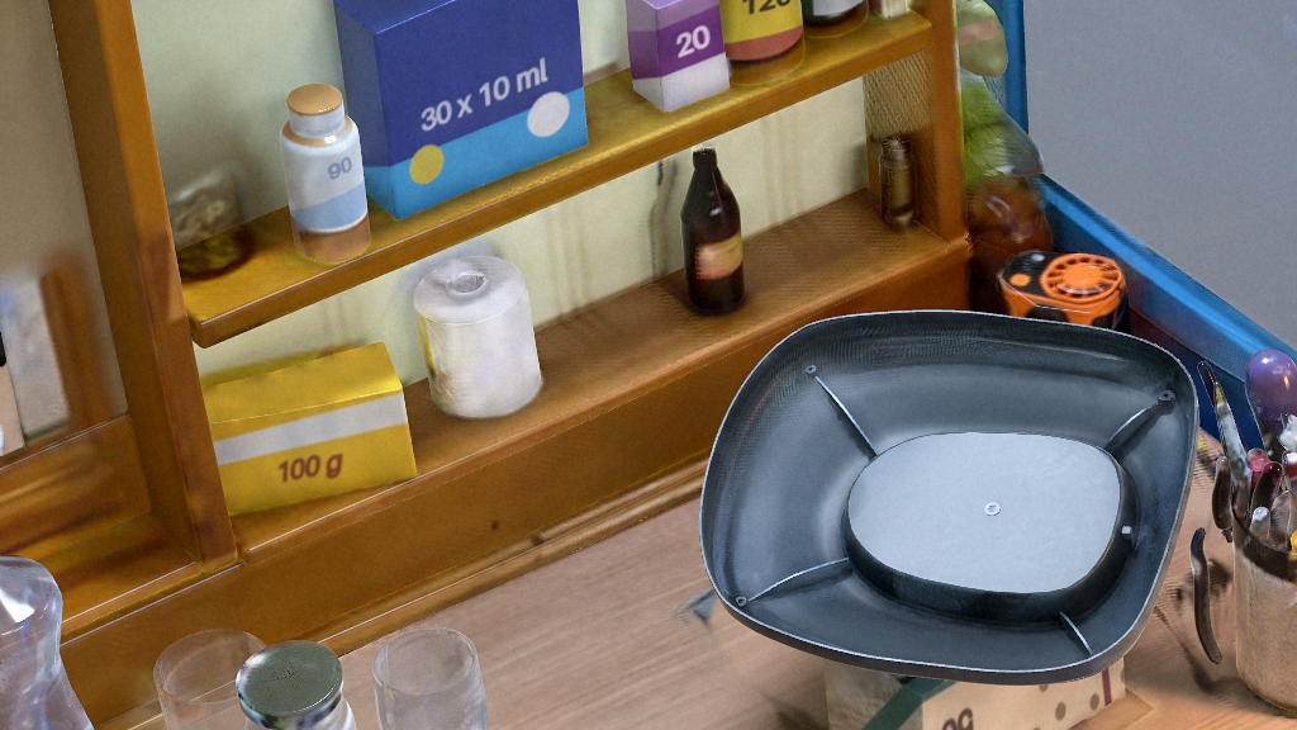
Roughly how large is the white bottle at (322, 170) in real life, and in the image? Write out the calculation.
Actual size: about 11.6 cm
Endpoints: (312, 83), (333, 262)
Size in pixels = sqrt((333 - 312)^2 + (262 - 83)^2) = 180 px
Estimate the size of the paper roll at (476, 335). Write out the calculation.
Actual size: about 10.7 cm
Endpoints: (463, 257), (490, 415)
Size in pixels = sqrt((490 - 463)^2 + (415 - 257)^2) = 160 px
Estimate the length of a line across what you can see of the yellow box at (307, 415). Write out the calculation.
Actual size: about 8.6 cm
Endpoints: (297, 365), (324, 494)
Size in pixels = sqrt((324 - 297)^2 + (494 - 365)^2) = 132 px
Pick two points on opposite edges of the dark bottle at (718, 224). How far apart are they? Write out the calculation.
Actual size: about 4.1 cm
Endpoints: (680, 227), (740, 223)
Size in pixels = sqrt((740 - 680)^2 + (227 - 223)^2) = 60 px
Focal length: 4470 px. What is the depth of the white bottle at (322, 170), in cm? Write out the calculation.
Distance = focal length * actual size / size in pixels = 4470 * 11.6 / 180 = 288.1 cm
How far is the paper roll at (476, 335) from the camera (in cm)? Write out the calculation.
Distance = focal length * actual size / size in pixels = 4470 * 10.7 / 160 = 298.9 cm
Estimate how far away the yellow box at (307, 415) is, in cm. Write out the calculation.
Distance = focal length * actual size / size in pixels = 4470 * 8.6 / 132 = 291.2 cm
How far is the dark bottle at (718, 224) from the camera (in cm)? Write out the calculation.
Distance = focal length * actual size / size in pixels = 4470 * 4.1 / 60 = 305.4 cm
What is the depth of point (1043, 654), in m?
2.674
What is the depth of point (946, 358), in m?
2.809
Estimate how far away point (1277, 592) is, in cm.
277.0
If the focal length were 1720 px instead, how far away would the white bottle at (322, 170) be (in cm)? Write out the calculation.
Distance = focal length * actual size / size in pixels = 1720 * 11.6 / 180 = 110.8 cm
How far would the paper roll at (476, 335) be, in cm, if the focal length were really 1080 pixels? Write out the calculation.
Distance = focal length * actual size / size in pixels = 1080 * 10.7 / 160 = 72.2 cm
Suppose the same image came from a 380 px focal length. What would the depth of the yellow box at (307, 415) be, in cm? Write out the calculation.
Distance = focal length * actual size / size in pixels = 380 * 8.6 / 132 = 24.8 cm
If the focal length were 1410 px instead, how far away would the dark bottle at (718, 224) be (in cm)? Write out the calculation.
Distance = focal length * actual size / size in pixels = 1410 * 4.1 / 60 = 96.3 cm
